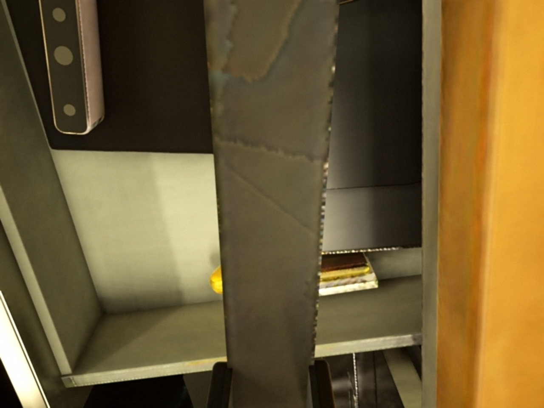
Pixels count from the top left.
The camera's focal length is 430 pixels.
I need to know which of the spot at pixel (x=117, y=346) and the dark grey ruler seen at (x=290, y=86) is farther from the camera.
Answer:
the spot at pixel (x=117, y=346)
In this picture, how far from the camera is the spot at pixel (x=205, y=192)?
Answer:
28.7cm
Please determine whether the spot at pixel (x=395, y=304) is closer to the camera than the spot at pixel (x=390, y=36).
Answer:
no
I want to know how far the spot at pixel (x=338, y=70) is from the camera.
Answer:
23.7cm
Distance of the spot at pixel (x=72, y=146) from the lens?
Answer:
24.5cm
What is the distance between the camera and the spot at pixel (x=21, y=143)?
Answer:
24.4cm
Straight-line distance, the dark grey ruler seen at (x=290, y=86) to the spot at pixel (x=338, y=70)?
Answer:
15.6cm
